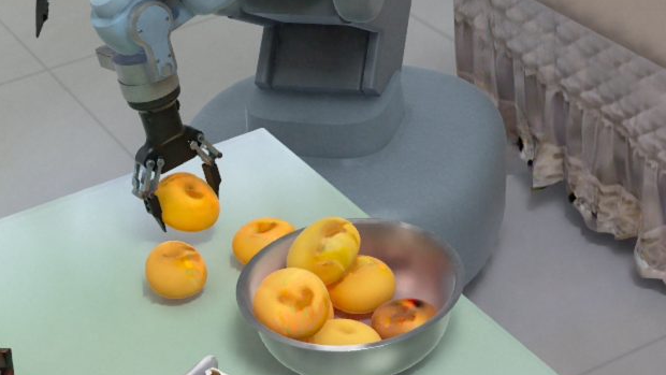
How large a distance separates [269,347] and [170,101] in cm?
35.7

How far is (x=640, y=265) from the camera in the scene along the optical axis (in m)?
2.423

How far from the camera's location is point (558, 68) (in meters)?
2.490

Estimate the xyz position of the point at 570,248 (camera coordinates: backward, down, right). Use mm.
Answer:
(-2579, 107, 416)

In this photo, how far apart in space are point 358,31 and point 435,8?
1123 mm

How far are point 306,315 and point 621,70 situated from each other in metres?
0.892

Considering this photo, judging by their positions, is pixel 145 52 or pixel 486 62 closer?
pixel 145 52

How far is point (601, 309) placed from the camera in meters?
2.419

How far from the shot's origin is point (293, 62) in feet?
7.918

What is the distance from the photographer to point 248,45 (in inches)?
134.17

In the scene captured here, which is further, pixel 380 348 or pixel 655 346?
pixel 655 346

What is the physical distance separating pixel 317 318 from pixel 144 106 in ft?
1.232

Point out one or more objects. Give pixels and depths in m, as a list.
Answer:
- yellow peach (181, 203): 1.914 m

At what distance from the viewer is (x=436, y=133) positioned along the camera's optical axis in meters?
2.426

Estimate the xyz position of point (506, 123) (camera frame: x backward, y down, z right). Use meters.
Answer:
(-2.707, -0.118, 0.318)

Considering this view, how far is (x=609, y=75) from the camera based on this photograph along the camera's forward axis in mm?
2369

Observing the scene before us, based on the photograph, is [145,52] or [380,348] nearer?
[380,348]

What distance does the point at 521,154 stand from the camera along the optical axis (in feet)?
8.875
